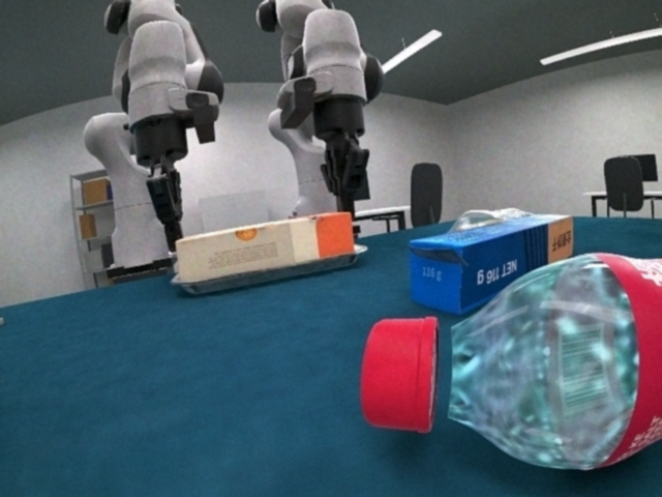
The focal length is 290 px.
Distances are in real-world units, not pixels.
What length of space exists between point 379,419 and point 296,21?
27.19 inches

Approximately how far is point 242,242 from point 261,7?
0.690 metres

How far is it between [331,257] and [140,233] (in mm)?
501

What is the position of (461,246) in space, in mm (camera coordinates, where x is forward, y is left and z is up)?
(165, -79, 1)

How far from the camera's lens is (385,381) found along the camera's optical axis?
0.200ft

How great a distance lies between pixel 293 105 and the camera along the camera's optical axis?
342 mm

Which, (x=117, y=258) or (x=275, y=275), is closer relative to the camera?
(x=275, y=275)

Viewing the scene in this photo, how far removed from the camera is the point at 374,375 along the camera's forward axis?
0.205 ft

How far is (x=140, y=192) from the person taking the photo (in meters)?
0.576

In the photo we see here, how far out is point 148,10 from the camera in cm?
35.8

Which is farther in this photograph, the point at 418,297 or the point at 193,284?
the point at 193,284

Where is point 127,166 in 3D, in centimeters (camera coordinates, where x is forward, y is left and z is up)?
(54.7, 47.2, 19.1)

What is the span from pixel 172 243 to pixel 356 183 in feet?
0.845

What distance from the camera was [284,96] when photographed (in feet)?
1.163

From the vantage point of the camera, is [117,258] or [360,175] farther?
[117,258]

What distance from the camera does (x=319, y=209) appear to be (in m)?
0.762

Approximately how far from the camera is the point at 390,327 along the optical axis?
0.233 ft
